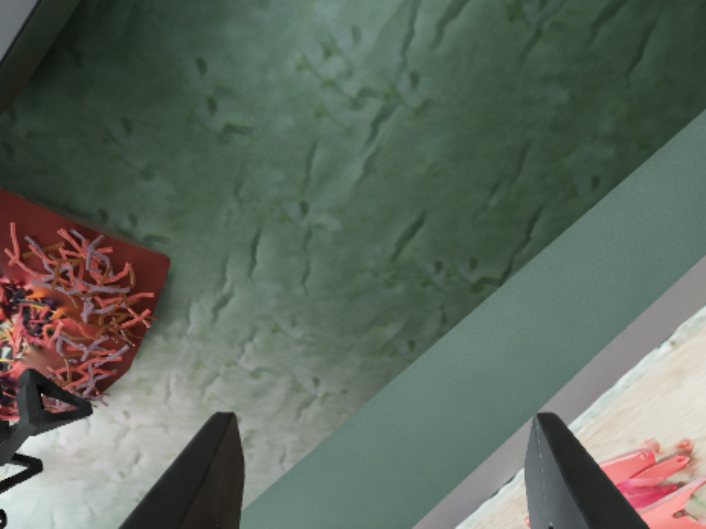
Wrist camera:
The distance from the fingertips to the spot at (703, 480) is 226 mm.
